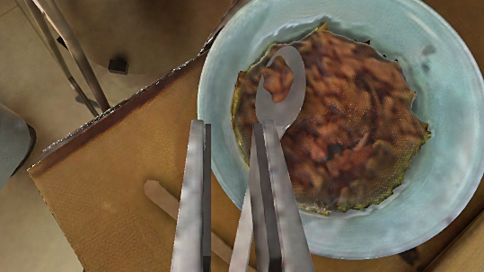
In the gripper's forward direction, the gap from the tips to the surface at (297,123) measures 10.6 centimetres.
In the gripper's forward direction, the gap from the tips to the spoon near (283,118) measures 10.2 centimetres.
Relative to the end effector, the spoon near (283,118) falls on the right.
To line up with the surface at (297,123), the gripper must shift right.
